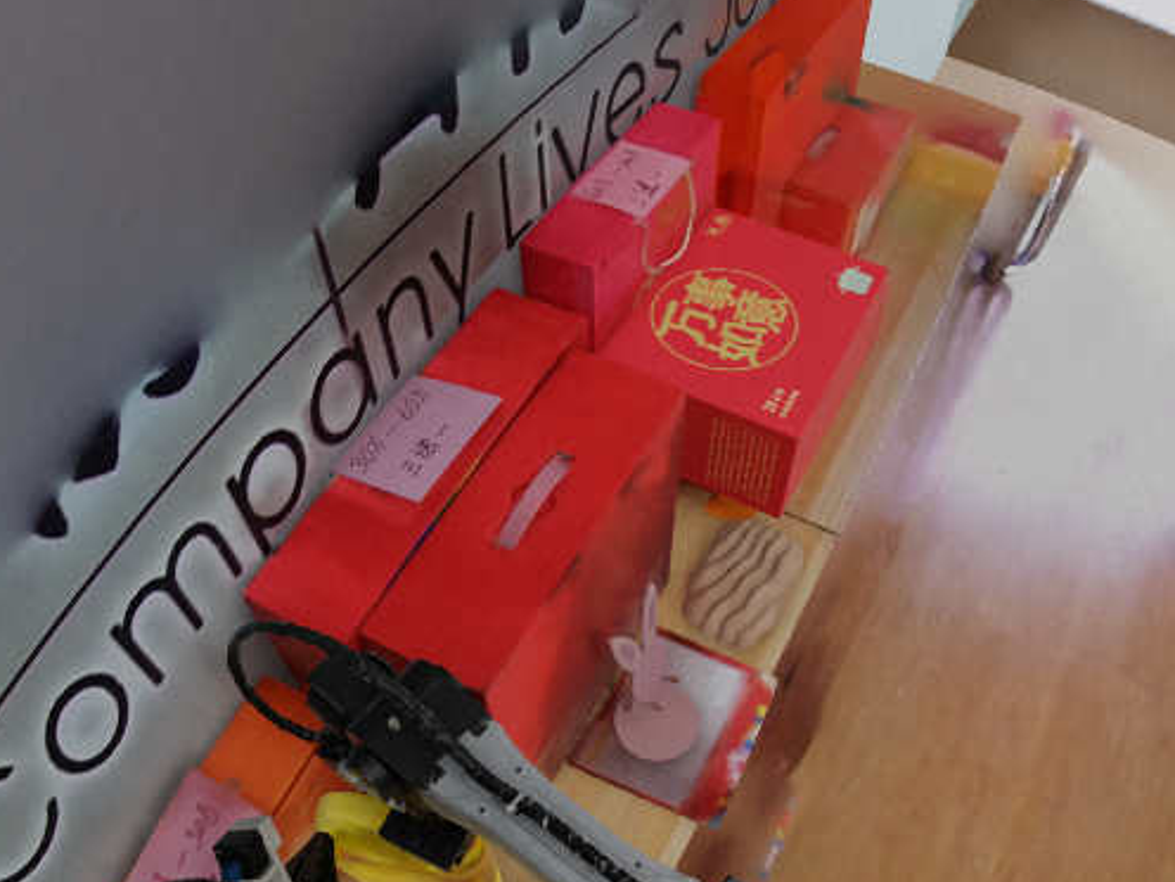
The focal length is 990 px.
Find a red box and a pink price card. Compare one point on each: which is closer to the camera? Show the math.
Red box: pixel (726, 307), depth ~ 110.9 cm
Pink price card: pixel (401, 430), depth ~ 84.9 cm
Depths: 84.9 < 110.9
Closer: pink price card
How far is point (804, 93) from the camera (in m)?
1.32
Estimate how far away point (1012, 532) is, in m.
2.10
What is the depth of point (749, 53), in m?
1.24
